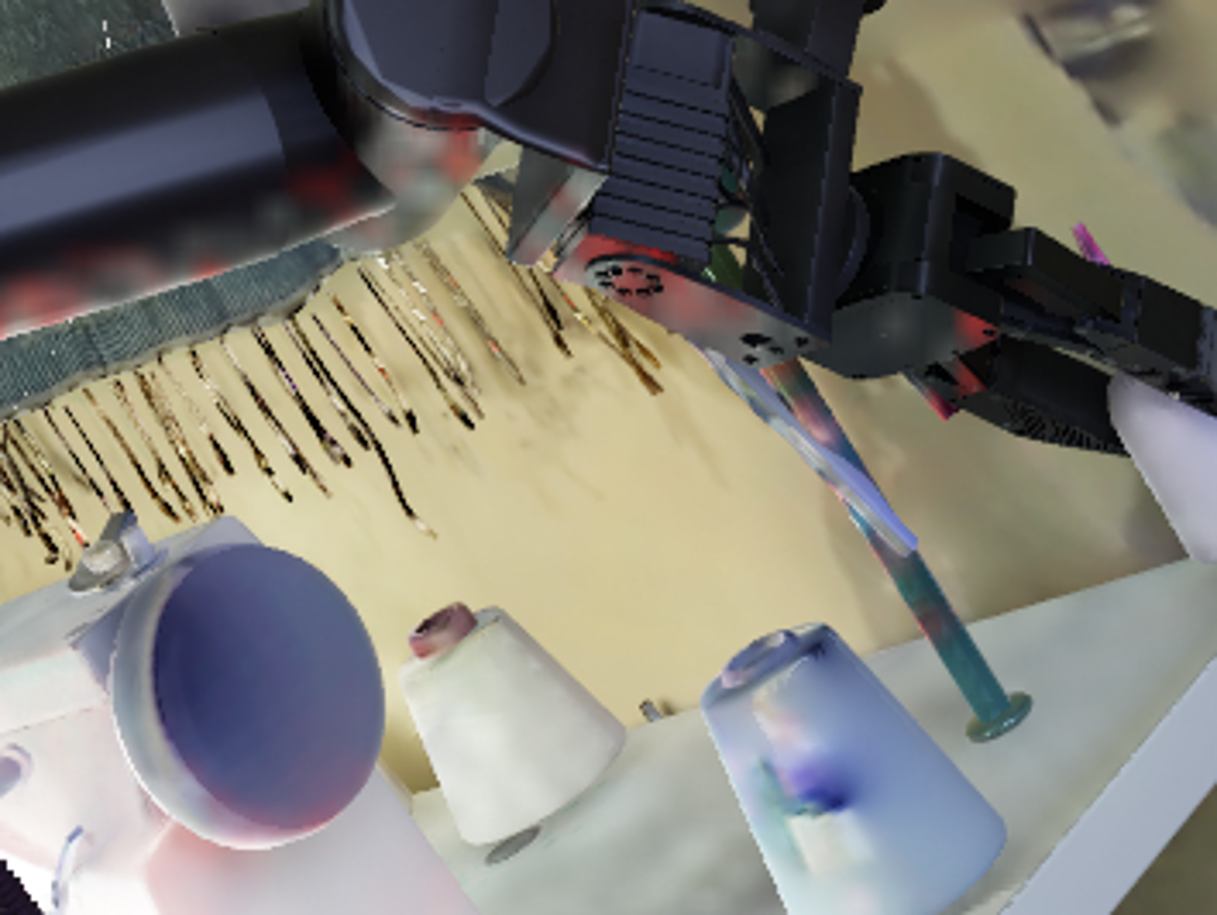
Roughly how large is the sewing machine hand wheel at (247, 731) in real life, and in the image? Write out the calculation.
Actual size ~ 10.2 cm
Opposite edges: (247, 543), (247, 849)
Size in pixels = 849 - 543 = 306 px
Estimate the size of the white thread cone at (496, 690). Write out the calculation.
Actual size ~ 9.7 cm
Opposite edges: (453, 602), (556, 810)
Size in pixels = sqrt((556 - 453)**2 + (810 - 602)**2) = 232 px
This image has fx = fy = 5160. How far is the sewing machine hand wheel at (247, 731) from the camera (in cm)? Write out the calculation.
Depth = focal length * actual size / size in pixels = 5160 * 10.2 / 306 = 172.0 cm
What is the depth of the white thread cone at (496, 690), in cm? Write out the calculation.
Depth = focal length * actual size / size in pixels = 5160 * 9.7 / 232 = 215.7 cm
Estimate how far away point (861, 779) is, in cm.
172.7
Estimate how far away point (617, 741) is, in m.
2.107
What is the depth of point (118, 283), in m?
1.628
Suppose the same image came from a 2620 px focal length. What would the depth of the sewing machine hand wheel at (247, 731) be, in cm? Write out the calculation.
Depth = focal length * actual size / size in pixels = 2620 * 10.2 / 306 = 87.3 cm
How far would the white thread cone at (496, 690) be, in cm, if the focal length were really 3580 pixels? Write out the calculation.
Depth = focal length * actual size / size in pixels = 3580 * 9.7 / 232 = 149.7 cm
